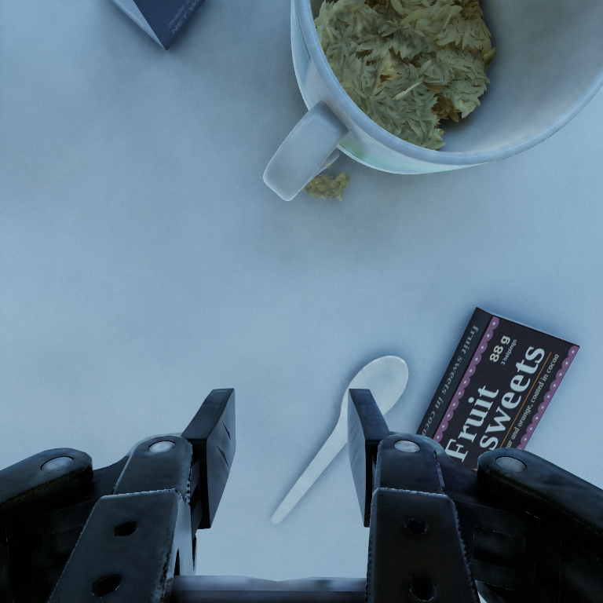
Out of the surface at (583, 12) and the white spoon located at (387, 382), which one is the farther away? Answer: the white spoon located at (387, 382)
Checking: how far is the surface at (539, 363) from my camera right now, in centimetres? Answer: 23.7 centimetres
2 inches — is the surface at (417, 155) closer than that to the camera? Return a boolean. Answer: false
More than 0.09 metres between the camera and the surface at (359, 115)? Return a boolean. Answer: true
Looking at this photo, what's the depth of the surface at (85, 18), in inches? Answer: 7.7 inches
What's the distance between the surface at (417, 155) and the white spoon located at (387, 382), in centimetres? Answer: 15.6 centimetres
